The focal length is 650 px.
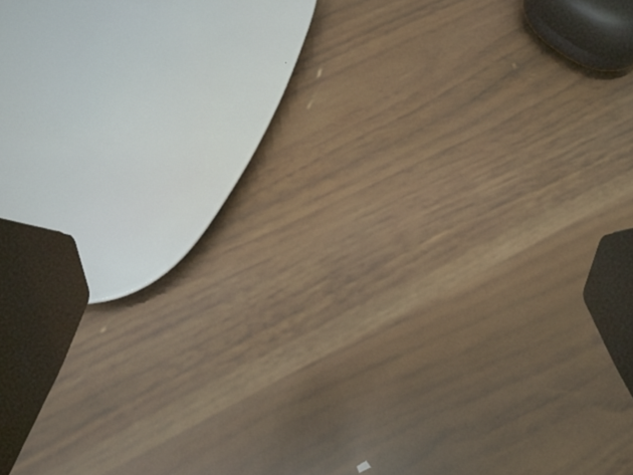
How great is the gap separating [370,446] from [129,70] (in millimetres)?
188

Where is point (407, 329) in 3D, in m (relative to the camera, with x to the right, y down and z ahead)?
(0.036, 0.036, 0.256)

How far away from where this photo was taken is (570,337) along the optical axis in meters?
0.260

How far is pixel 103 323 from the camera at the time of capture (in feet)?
0.811

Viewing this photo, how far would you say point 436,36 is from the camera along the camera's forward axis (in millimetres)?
313

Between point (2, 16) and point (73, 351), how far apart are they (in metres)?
0.159

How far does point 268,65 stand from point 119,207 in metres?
0.088

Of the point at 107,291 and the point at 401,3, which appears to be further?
the point at 401,3

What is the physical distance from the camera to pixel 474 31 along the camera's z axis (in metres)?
0.316

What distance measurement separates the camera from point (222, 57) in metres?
0.285

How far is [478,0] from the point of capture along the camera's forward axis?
1.063 ft

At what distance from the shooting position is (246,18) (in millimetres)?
291

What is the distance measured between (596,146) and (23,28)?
0.866ft

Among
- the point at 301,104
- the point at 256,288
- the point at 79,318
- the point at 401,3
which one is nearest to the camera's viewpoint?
the point at 79,318

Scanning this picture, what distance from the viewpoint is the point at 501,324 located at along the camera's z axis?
260 millimetres

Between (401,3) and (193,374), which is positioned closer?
(193,374)

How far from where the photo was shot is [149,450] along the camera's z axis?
0.758 feet

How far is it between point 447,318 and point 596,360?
6.1 cm

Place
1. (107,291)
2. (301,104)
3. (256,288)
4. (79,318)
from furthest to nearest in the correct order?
(301,104) > (256,288) > (107,291) > (79,318)

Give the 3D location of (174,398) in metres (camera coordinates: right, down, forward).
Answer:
(-0.052, 0.059, 0.239)

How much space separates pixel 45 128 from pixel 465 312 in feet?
0.622

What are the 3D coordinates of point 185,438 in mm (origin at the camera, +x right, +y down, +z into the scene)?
(-47, 72, 234)

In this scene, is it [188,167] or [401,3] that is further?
[401,3]
